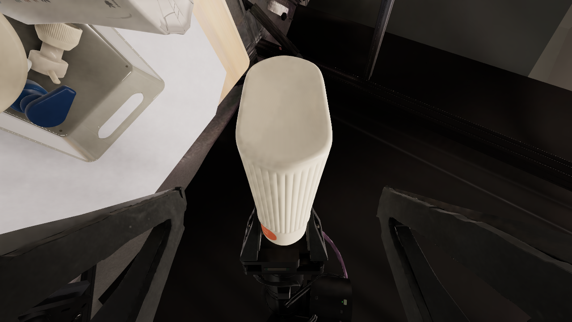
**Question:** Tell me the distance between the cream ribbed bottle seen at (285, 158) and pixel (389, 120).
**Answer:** about 156.1 cm

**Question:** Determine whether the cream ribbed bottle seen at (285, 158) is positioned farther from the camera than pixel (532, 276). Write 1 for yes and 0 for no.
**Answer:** 1

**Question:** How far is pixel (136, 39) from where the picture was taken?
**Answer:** about 33.8 cm

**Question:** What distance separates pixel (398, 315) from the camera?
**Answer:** about 112.7 cm

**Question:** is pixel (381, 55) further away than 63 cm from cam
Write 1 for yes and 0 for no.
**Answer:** 1

